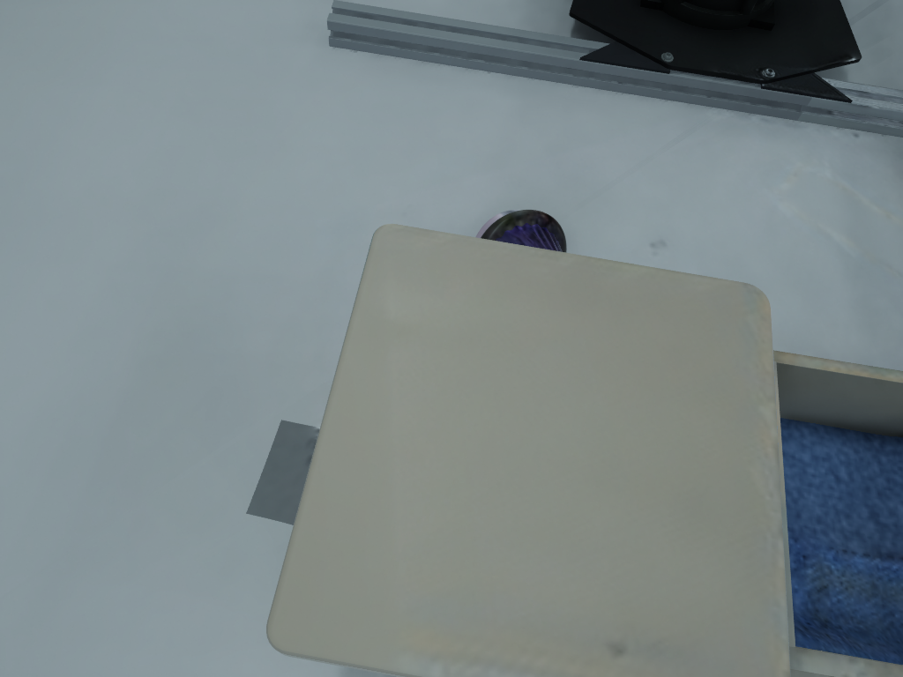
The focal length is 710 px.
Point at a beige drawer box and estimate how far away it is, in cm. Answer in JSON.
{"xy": [443, 505], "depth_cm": 21.6}
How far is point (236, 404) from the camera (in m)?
0.339
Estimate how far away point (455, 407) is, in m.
0.232
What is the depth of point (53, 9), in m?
0.459
